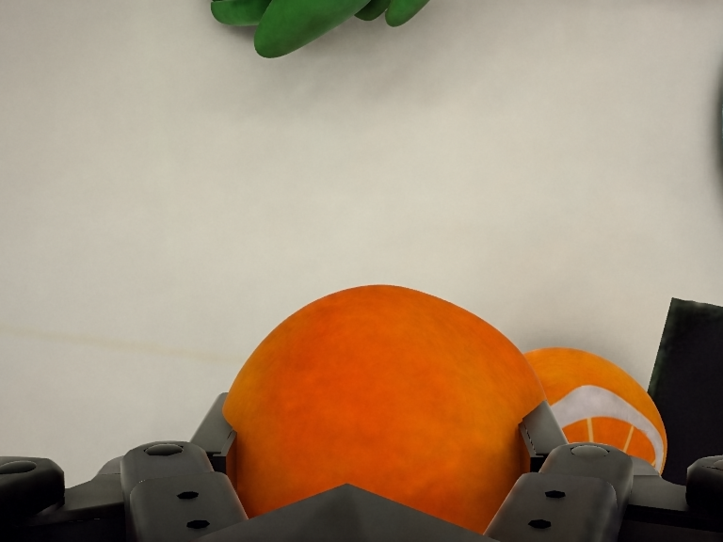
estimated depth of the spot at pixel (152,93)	28.2 centimetres
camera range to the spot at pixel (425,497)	16.1 centimetres
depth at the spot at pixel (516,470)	17.2 centimetres
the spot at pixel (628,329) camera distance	31.5 centimetres
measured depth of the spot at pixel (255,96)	28.5 centimetres
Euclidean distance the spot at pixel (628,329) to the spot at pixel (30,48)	18.0 centimetres
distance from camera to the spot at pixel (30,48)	27.6 centimetres
